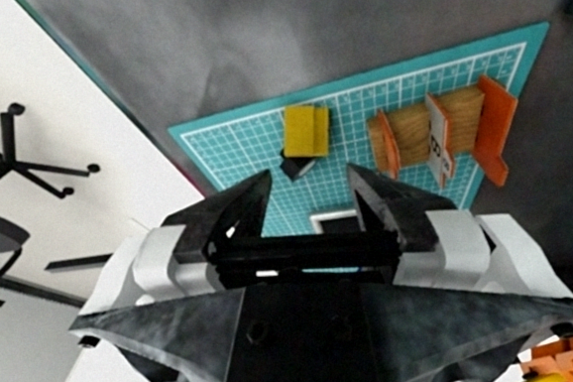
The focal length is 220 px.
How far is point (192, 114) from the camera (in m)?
0.201
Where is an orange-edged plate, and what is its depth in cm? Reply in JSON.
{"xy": [498, 129], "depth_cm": 15.6}
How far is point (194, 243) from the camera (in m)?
0.078
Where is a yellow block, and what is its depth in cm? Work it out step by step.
Location: (300, 121)
Opposite edges: (306, 106), (306, 156)
Span in the image = 156 - 106 = 50 px
Actual span ≈ 4.2 cm
Depth = focal length · actual span / span in the image = 220 · 4.2 / 50 = 18.5 cm
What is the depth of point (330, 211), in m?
0.286
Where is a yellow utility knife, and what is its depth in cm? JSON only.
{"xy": [534, 381], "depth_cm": 29.8}
